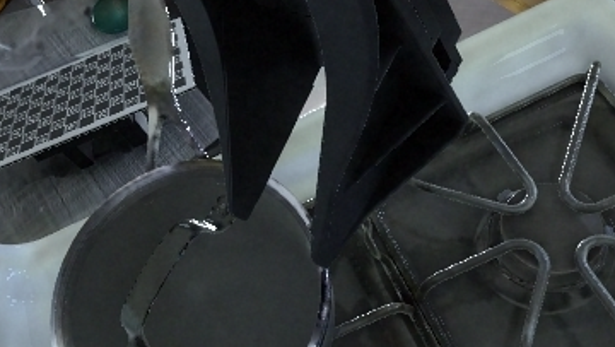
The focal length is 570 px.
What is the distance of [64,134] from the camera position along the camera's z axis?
2.170ft

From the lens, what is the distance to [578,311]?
423 millimetres

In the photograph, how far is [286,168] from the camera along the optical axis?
48.3 cm

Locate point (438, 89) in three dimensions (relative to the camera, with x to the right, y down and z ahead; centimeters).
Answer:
(4.4, -2.9, 20.1)

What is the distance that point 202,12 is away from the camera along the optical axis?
20.2cm

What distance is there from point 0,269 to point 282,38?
350 millimetres

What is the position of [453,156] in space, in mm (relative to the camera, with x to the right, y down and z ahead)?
(116, -14, 477)

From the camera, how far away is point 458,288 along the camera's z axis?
17.43 inches

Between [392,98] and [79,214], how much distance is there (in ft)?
1.91

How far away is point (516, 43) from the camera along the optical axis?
1.619 ft

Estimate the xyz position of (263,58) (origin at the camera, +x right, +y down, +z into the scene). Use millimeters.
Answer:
(-19, -46, 231)

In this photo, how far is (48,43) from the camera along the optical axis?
0.83 metres

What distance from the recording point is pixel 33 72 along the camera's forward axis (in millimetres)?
811

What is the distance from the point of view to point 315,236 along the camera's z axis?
215 millimetres
